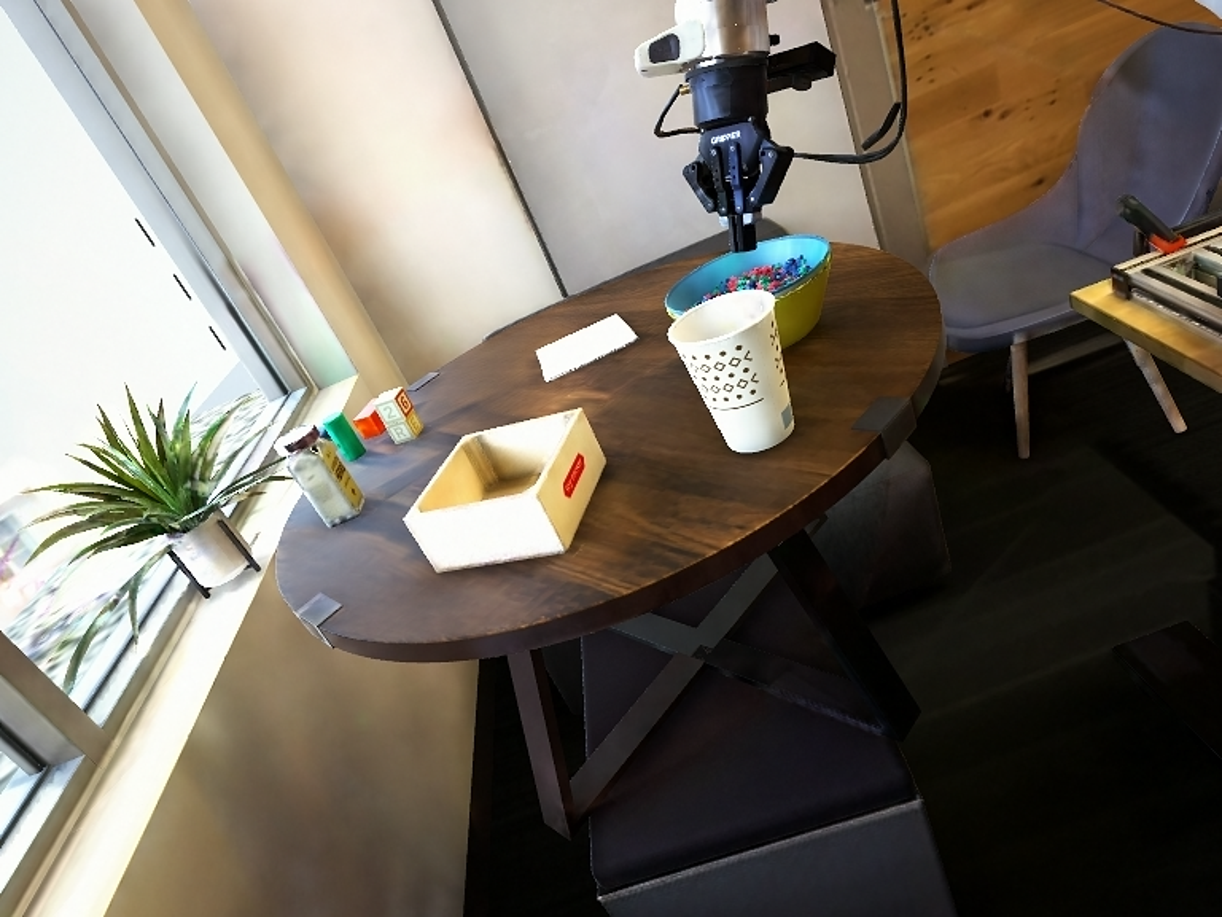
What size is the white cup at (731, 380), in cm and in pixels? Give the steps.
Physical size ≈ 13.3 cm
Edge pixels: (718, 296), (742, 451)
Size in the image = √((742 − 718)² + (451 − 296)²) = 157 px
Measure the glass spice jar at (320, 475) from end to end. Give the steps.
Physical size ≈ 9.3 cm
Edge pixels: (303, 449), (350, 520)
Size in the image = √((350 − 303)² + (520 − 449)²) = 85 px
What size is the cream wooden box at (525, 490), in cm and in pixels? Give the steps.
Physical size ≈ 17.8 cm
Edge pixels: (403, 520), (601, 473)
Size in the image = √((601 − 403)² + (520 − 473)²) = 204 px
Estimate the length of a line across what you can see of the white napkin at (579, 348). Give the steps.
Physical size ≈ 12.3 cm
Edge pixels: (541, 366), (628, 326)
Size in the image = √((628 − 541)² + (366 − 326)²) = 96 px
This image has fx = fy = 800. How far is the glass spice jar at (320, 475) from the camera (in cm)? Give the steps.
Distance = focal length × physical size / size in the image = 800 × 9.3 / 85 = 87.5 cm
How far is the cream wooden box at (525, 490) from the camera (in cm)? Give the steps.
Distance = focal length × physical size / size in the image = 800 × 17.8 / 204 = 69.8 cm
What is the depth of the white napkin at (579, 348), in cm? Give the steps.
Distance = focal length × physical size / size in the image = 800 × 12.3 / 96 = 102.5 cm
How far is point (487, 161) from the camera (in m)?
2.224
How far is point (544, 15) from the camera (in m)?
2.065
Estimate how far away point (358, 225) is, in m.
2.267
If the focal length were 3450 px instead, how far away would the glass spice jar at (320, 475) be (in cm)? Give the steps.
Distance = focal length × physical size / size in the image = 3450 × 9.3 / 85 = 377.5 cm
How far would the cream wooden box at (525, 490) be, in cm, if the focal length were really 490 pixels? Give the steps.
Distance = focal length × physical size / size in the image = 490 × 17.8 / 204 = 42.8 cm
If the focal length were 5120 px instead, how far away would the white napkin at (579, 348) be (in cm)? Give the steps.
Distance = focal length × physical size / size in the image = 5120 × 12.3 / 96 = 656.0 cm
